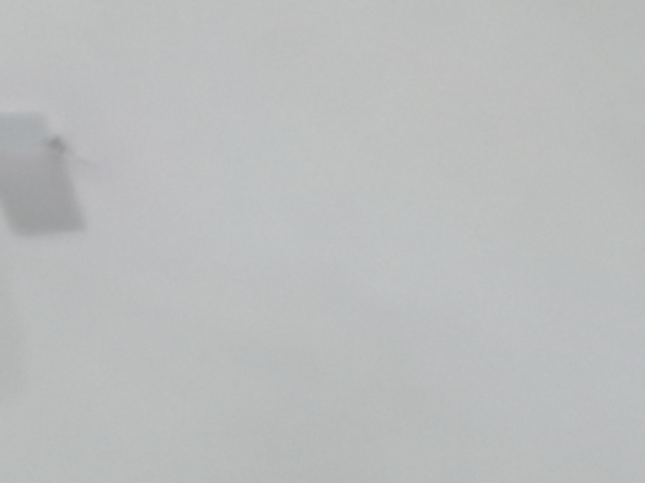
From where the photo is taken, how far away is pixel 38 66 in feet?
1.623

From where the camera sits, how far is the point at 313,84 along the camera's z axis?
557mm

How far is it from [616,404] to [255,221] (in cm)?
18.1

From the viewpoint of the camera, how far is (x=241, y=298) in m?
0.457

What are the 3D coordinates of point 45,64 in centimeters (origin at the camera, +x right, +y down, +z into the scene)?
(-12.8, -8.2, 49.7)

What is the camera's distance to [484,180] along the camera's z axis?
559mm

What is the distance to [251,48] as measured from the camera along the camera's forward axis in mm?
557

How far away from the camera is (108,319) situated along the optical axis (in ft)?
1.399

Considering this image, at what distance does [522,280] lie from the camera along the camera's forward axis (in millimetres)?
525

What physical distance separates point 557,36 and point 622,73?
0.149ft

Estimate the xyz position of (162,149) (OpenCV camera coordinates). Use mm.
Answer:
(-73, -42, 491)

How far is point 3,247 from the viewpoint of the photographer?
429 mm

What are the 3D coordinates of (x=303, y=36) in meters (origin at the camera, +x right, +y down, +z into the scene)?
(-0.010, -0.110, 0.578)

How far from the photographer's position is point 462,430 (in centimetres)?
45.8
